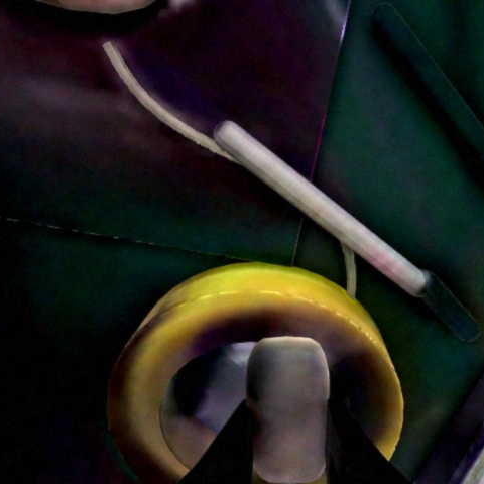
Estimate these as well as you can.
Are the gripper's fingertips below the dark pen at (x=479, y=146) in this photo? Yes.
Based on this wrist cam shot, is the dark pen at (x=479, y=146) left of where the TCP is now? No.
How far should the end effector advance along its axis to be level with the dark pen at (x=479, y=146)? 2.7 cm.
